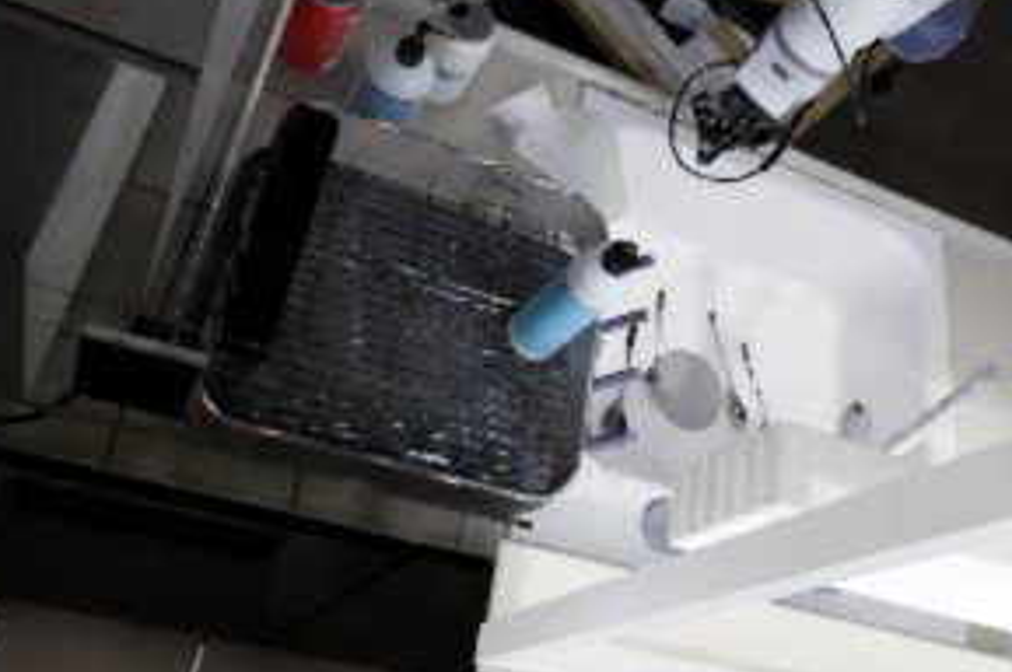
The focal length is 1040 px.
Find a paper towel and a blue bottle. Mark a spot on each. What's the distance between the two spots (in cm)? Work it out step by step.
Paper towel: pixel (590, 173), depth ≈ 119.7 cm
Blue bottle: pixel (562, 292), depth ≈ 89.4 cm
Difference in the image plane ≈ 12.0 cm
Depth difference = 119.7 - 89.4 = 30.3 cm
Straight-line distance = √(difference in the image plane² + depth difference²) = √(12.0² + 30.3²) = 32.6 cm
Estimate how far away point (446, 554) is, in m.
0.956
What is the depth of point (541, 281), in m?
1.040
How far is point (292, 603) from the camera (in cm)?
142.3
